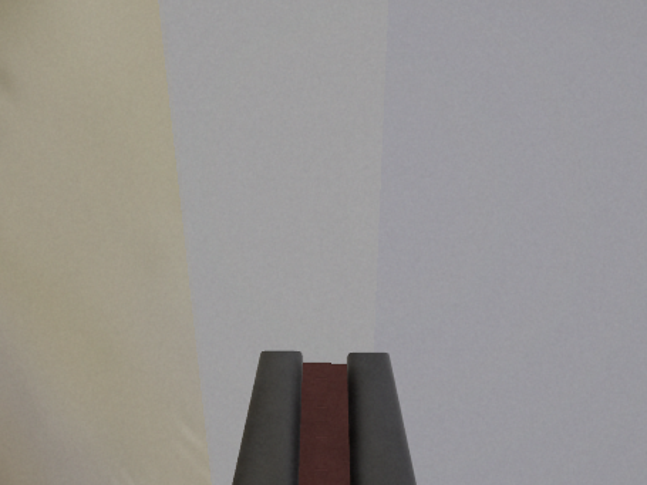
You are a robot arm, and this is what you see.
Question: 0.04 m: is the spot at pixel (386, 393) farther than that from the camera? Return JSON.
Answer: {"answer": true}

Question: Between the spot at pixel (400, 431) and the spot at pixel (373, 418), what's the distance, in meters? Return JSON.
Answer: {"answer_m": 0.003}

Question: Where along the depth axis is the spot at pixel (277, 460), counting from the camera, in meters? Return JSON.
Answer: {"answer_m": 0.085}

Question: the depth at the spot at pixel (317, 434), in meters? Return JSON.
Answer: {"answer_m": 0.089}

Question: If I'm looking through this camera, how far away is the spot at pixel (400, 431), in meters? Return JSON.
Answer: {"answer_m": 0.088}

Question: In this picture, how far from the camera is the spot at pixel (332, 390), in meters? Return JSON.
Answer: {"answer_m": 0.094}

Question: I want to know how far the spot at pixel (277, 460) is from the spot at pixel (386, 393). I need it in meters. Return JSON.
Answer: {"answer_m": 0.013}

